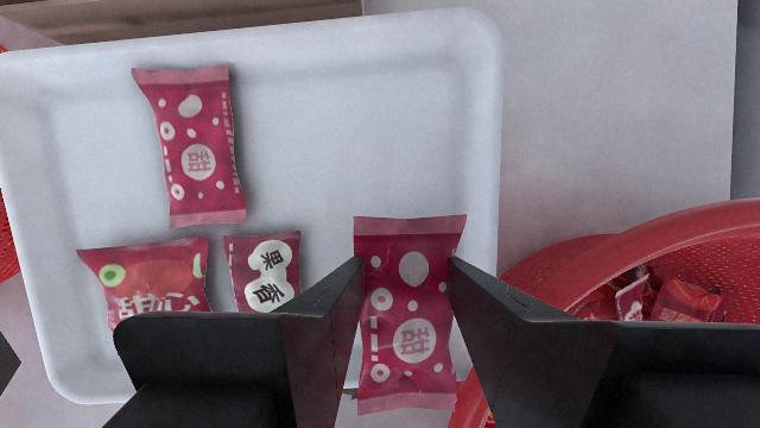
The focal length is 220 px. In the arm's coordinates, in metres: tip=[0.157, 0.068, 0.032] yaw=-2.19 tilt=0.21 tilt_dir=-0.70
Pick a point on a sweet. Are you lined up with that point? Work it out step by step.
Sweet: at (632, 310)
Going straight down, the gripper lands at: (395, 243)
Error right in the picture ≈ 0.209 m
Error up in the picture ≈ -0.066 m
Picture right, in the arm's axes = (cos(yaw), sin(yaw)) = (cos(-2.19), sin(-2.19)) = (-0.580, -0.814)
Picture up, in the arm's axes = (-sin(yaw), cos(yaw)) = (0.814, -0.580)
Move = error right × picture right + error up × picture up = 0.209 × (-0.580, -0.814) + (-0.066) × (0.814, -0.580) = (-0.175, -0.132) m
Target = tip + move = (0.157, 0.068) + (-0.175, -0.132) = (-0.018, -0.064) m
Distance to move = √((-0.175)² + (-0.132)²) = 0.219 m
Lined up (within 0.02 m)? 0.219 ≥ 0.02, so no
